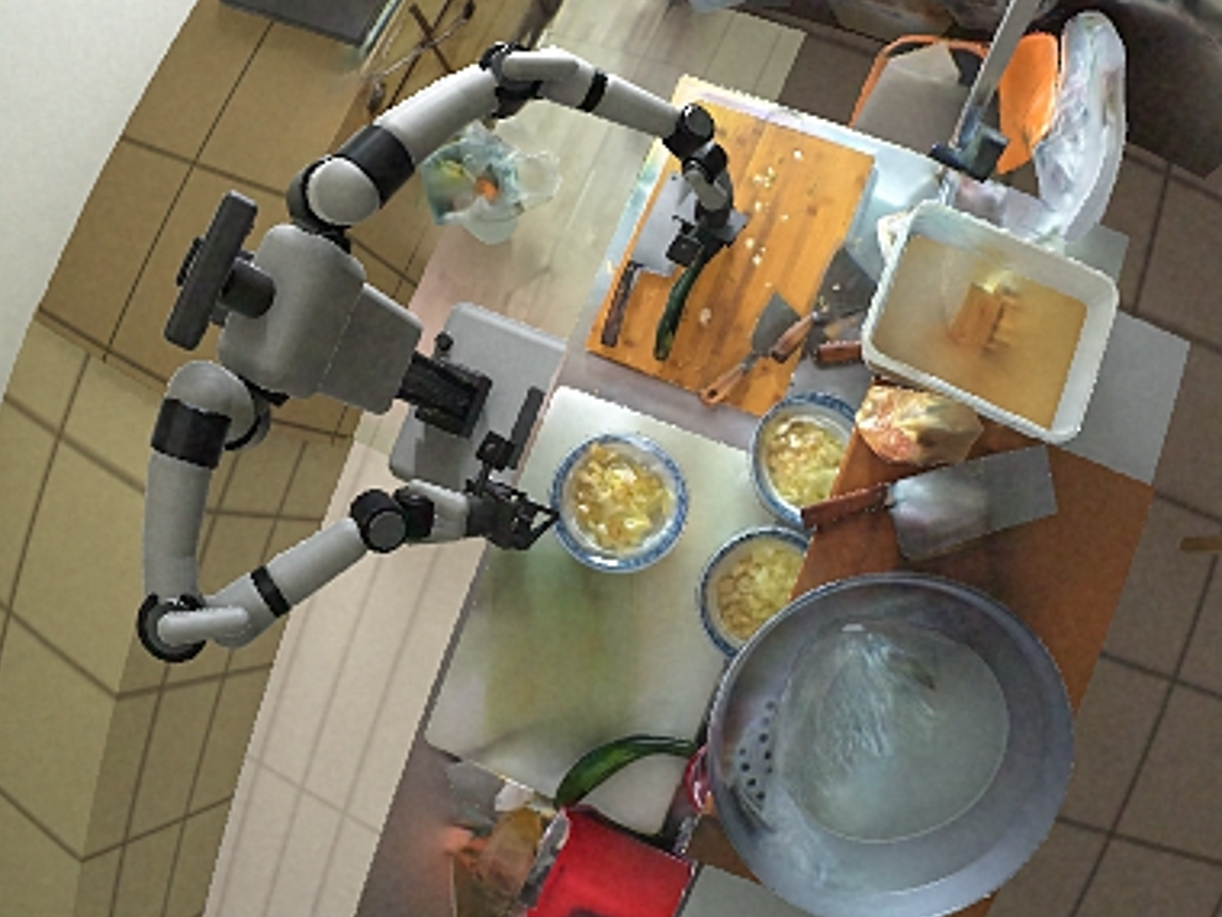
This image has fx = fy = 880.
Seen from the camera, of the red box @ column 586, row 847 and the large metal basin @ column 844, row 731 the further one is the red box.
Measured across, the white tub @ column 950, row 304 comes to 30 cm.
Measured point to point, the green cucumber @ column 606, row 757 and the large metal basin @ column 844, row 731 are 48 cm apart.
